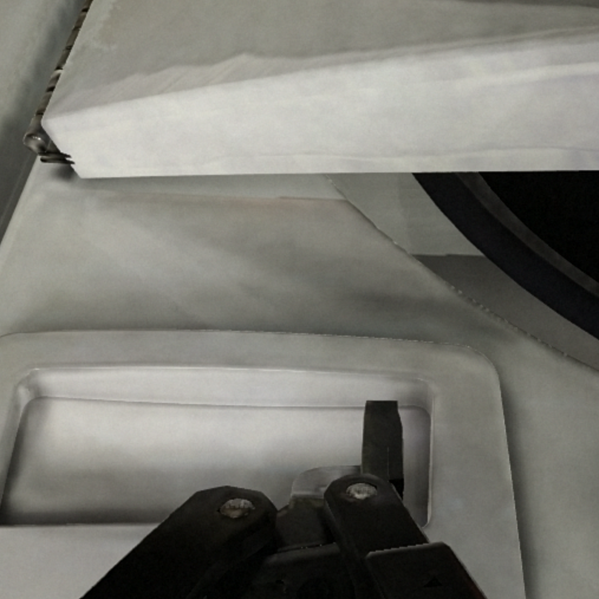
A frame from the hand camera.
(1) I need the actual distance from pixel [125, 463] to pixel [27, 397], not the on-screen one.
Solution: Roughly 3.3 cm
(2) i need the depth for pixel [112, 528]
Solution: Roughly 17.4 cm
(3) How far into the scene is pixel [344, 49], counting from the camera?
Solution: Roughly 18.8 cm
